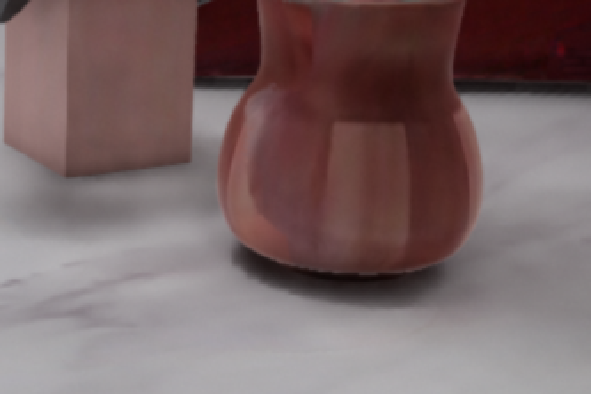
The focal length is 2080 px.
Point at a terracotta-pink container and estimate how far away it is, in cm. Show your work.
Position in the image: (361, 110)
Edges: (227, 123), (472, 123)
Apparent size = 472 - 227 = 245 px
Real size ~ 8.6 cm
Depth = focal length * real size / apparent size = 2080 * 8.6 / 245 = 73.0 cm
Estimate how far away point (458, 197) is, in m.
0.721
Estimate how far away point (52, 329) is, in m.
0.680
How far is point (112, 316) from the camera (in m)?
0.693
